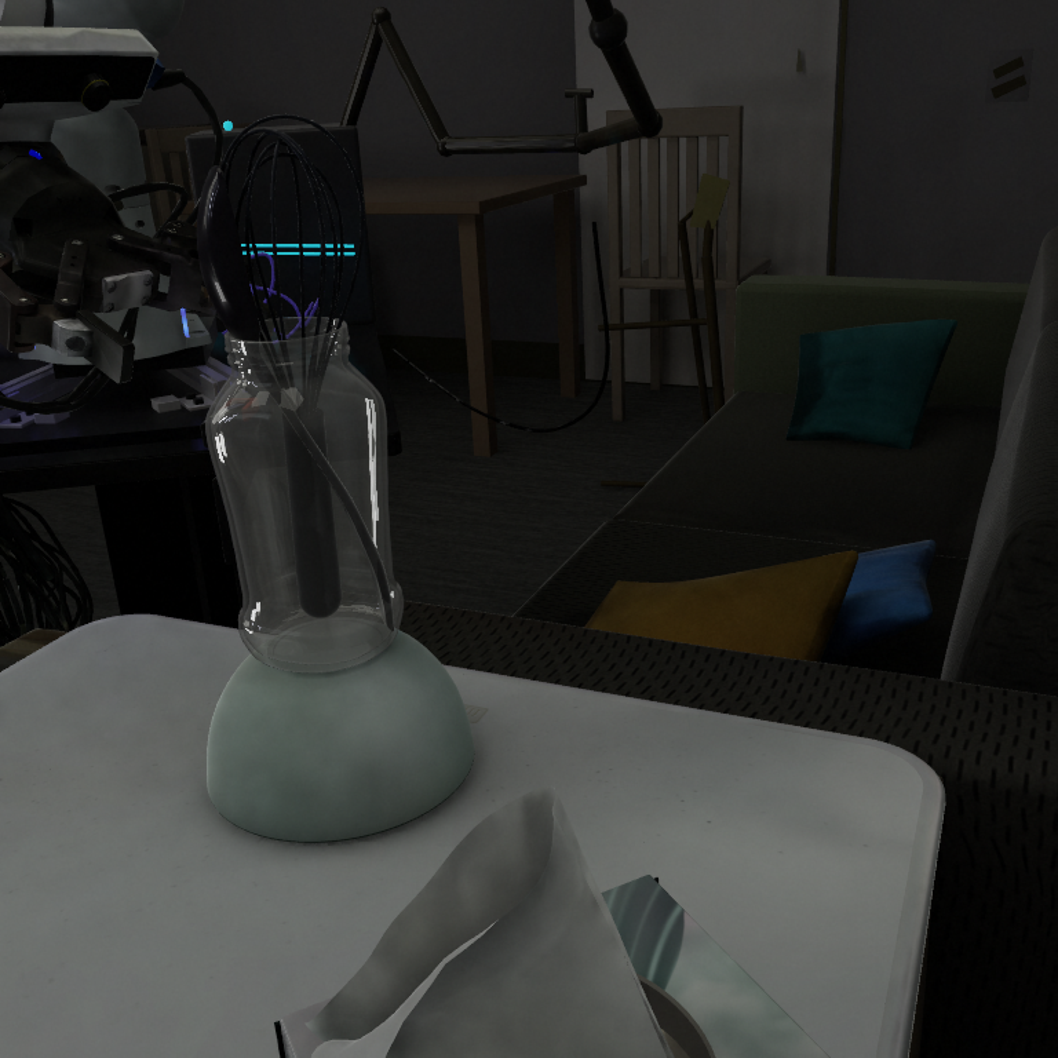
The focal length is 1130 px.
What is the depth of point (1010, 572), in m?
0.77
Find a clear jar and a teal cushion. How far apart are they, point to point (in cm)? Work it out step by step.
Clear jar: at (331, 531), depth ~ 54.9 cm
Teal cushion: at (845, 397), depth ~ 186.8 cm
Difference across the image ~ 65.8 cm
Depth difference = 186.8 - 54.9 = 131.9 cm
Straight-line distance = sqrt(difference across the image**2 + depth difference**2) = sqrt(65.8**2 + 131.9**2) = 147.4 cm
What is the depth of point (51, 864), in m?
0.56
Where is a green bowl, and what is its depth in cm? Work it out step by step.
Location: (379, 712)
Opposite edges: (206, 762), (468, 719)
Apparent span = sqrt((468 - 206)**2 + (762 - 719)**2) = 266 px
True span ~ 14.0 cm
Depth = focal length * true span / apparent span = 1130 * 14.0 / 266 = 59.5 cm
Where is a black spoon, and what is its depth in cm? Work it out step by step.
Location: (216, 208)
Opposite edges: (203, 183), (240, 340)
Apparent span = sqrt((240 - 203)**2 + (340 - 183)**2) = 161 px
True span ~ 7.2 cm
Depth = focal length * true span / apparent span = 1130 * 7.2 / 161 = 50.5 cm
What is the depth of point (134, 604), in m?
1.17
